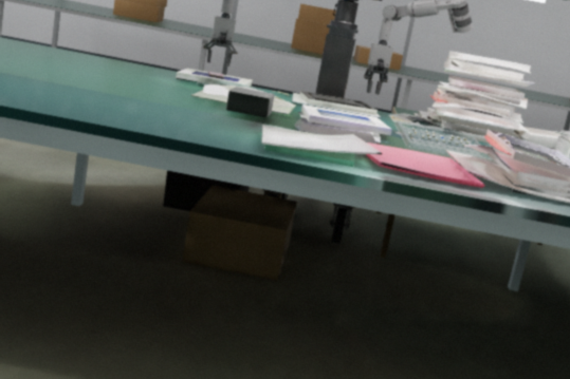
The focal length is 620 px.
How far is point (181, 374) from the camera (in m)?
1.819
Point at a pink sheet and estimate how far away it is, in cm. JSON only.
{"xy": [400, 162], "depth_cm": 179.1}
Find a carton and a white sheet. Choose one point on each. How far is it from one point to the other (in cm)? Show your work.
Carton: at (261, 231), depth ≈ 251.2 cm
White sheet: at (288, 135), depth ≈ 183.2 cm
Difference across the image ≈ 42.9 cm
Depth difference = 251.2 − 183.2 = 68.0 cm
Distance = √(difference across the image² + depth difference²) = √(42.9² + 68.0²) = 80.4 cm
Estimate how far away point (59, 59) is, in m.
2.593
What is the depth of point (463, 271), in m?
3.036
